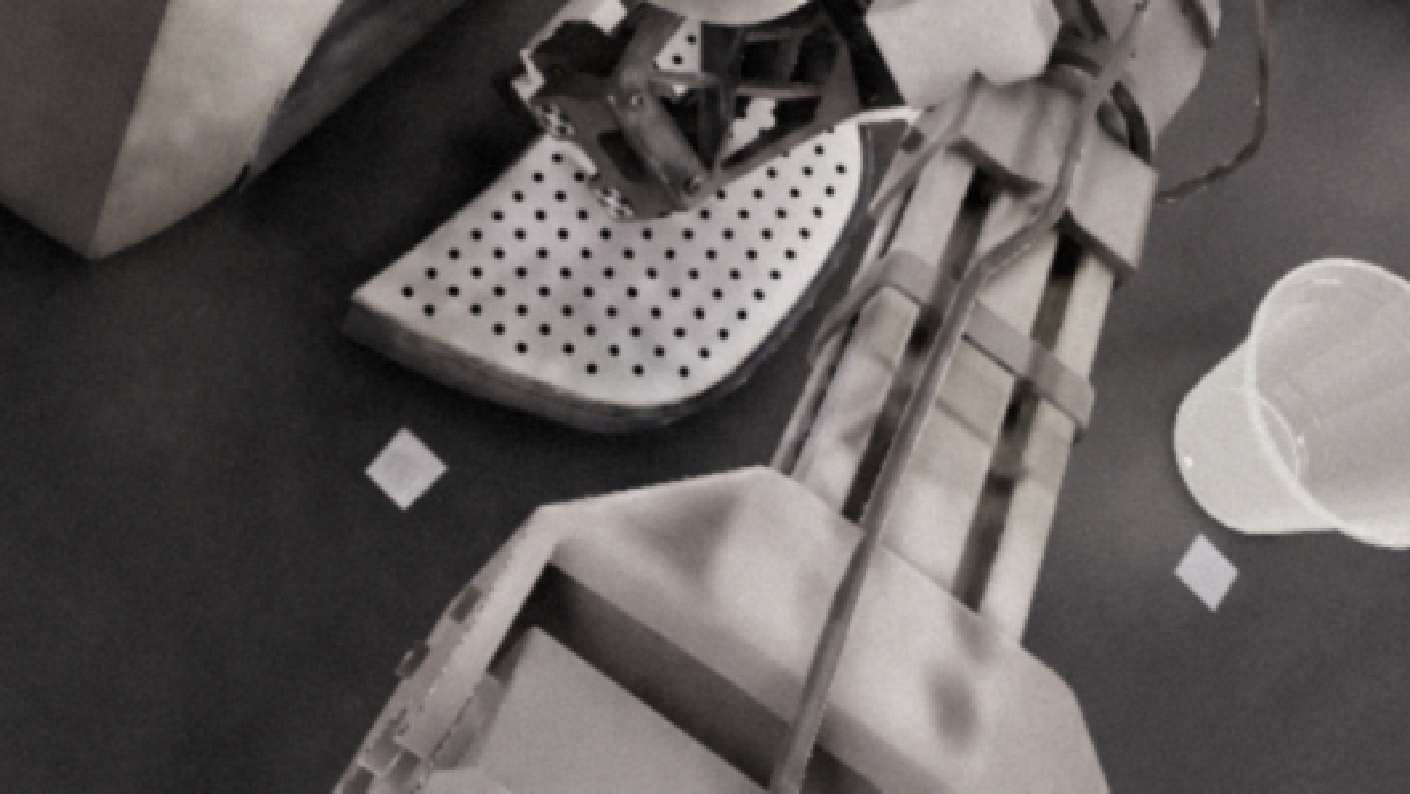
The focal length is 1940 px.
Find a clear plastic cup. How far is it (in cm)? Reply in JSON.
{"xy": [1368, 370], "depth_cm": 67.0}
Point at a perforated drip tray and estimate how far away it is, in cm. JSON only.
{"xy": [548, 354], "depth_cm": 55.9}
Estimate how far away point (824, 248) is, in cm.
61.0
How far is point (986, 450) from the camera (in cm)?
29.7
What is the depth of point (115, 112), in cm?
44.2
